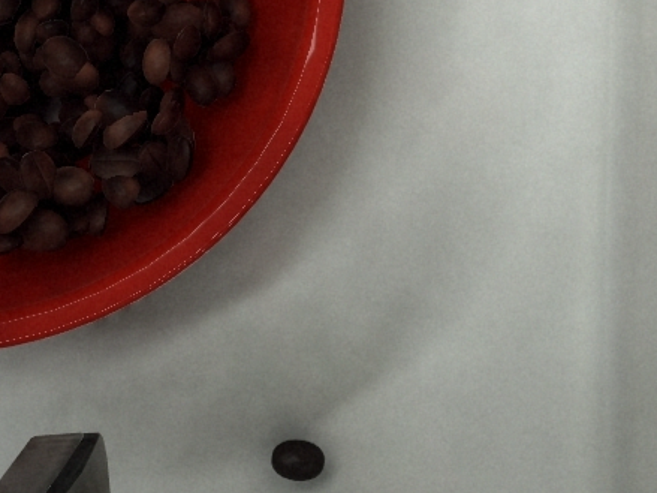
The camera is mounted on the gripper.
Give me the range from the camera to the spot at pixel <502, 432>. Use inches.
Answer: 13.5 in
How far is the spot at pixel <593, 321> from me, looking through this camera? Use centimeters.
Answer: 34.5 cm
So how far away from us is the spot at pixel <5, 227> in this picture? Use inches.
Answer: 12.2 in
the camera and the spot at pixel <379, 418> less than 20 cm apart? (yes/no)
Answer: No
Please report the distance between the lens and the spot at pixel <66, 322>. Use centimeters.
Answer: 28.9 cm
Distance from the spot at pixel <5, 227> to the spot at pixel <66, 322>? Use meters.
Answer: 0.033 m
